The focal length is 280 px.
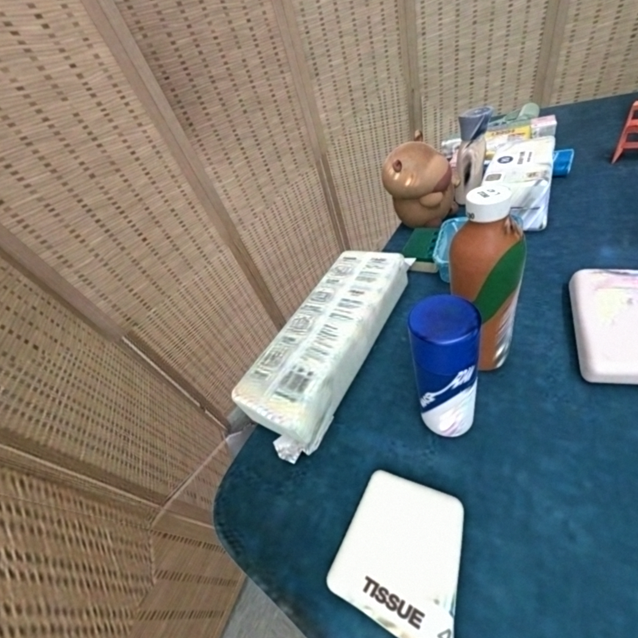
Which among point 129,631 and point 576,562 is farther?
point 129,631

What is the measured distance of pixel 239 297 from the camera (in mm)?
1168

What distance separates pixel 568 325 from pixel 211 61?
3.653 feet

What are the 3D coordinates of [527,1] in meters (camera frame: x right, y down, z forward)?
(0.767, -1.157, 0.959)

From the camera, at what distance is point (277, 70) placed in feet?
3.10

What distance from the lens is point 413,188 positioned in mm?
485

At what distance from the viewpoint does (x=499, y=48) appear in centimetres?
104.8

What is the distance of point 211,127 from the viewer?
2.967 feet

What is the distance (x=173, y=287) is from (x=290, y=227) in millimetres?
526

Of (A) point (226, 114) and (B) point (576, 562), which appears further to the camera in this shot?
(A) point (226, 114)

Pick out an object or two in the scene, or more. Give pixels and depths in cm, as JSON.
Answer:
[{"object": "large white paper roll pack", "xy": [345, 318], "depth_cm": 35.8}, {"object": "white packet", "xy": [408, 579], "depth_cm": 20.3}, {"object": "blue capped bottle", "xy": [436, 397], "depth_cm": 23.4}]

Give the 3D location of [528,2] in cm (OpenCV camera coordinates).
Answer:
(77.0, -115.5, 95.9)

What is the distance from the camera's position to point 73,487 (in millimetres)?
453

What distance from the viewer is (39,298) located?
2.207 ft

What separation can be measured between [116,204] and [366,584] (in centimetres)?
97.4

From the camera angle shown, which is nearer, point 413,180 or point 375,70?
point 413,180

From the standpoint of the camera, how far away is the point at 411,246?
0.49 meters

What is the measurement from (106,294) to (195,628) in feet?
2.87
